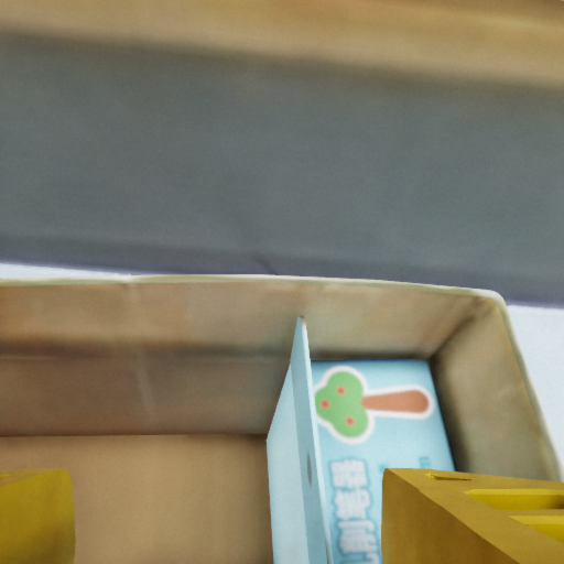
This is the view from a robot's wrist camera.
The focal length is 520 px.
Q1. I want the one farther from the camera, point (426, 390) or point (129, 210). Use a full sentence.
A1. Of point (426, 390) and point (129, 210), the more distant from the viewpoint is point (129, 210).

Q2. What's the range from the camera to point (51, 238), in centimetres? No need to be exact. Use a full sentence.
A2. From the look of it, point (51, 238) is 18 centimeters from the camera.

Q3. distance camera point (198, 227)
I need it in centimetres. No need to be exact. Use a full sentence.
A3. From the look of it, point (198, 227) is 18 centimeters from the camera.

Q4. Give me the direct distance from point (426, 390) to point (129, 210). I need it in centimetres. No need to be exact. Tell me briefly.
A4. Straight-line distance, point (426, 390) to point (129, 210): 11 centimeters.

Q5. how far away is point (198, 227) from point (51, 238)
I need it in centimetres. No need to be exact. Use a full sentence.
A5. The segment joining point (51, 238) and point (198, 227) has a length of 5 centimeters.

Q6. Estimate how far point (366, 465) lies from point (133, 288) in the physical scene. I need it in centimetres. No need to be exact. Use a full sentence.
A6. distance from point (133, 288) to point (366, 465) is roughly 6 centimeters

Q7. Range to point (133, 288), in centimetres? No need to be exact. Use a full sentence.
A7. From the look of it, point (133, 288) is 9 centimeters from the camera.

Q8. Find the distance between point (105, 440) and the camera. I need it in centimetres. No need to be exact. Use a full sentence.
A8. Along the camera's viewing axis, point (105, 440) is 16 centimeters out.

